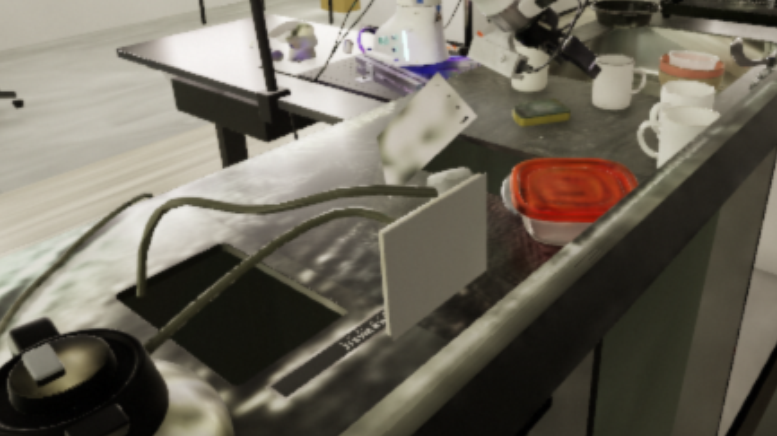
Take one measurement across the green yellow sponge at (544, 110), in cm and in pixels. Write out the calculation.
Actual size: about 10.0 cm
Opposite edges: (513, 115), (568, 107)
Size in pixels = sqrt((568 - 513)^2 + (115 - 107)^2) = 56 px
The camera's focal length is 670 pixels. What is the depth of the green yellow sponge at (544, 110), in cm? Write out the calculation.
Distance from the camera = focal length * actual size / size in pixels = 670 * 10.0 / 56 = 119.6 cm
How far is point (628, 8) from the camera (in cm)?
185.1
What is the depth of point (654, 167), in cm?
99.4
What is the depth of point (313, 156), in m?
1.054
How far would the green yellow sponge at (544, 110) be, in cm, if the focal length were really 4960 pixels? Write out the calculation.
Distance from the camera = focal length * actual size / size in pixels = 4960 * 10.0 / 56 = 885.7 cm
